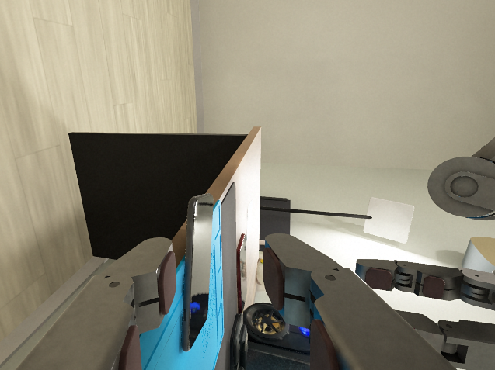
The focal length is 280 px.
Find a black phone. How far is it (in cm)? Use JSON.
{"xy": [200, 267], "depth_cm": 26.5}
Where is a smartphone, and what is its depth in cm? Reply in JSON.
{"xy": [241, 284], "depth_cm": 56.4}
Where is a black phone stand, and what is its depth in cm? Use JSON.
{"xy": [238, 330], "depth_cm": 52.0}
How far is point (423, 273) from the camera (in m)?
0.370
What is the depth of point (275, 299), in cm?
15.7
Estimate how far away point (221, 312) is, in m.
0.418
